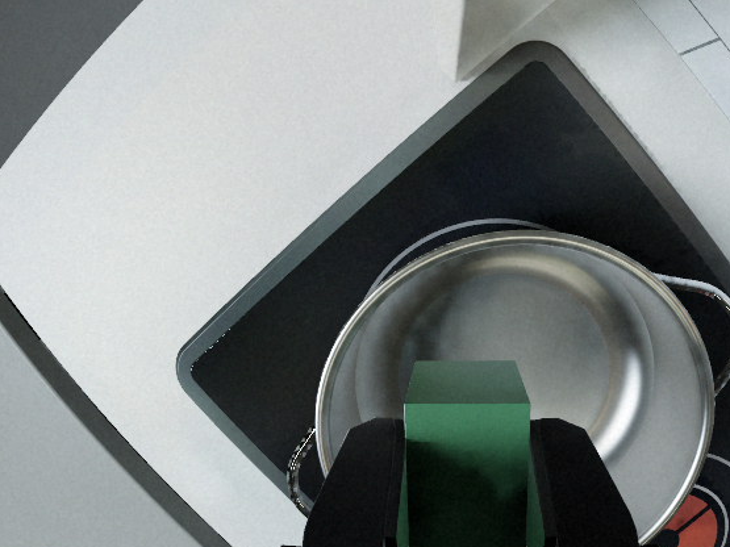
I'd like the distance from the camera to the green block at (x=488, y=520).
Close to 13 centimeters.
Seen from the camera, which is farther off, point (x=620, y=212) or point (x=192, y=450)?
Point (x=192, y=450) is more distant.
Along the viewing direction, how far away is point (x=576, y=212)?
It's 22 centimeters away.
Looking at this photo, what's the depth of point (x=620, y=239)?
That's 22 centimeters.
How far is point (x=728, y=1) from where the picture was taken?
The camera is 15 centimeters from point (x=728, y=1).
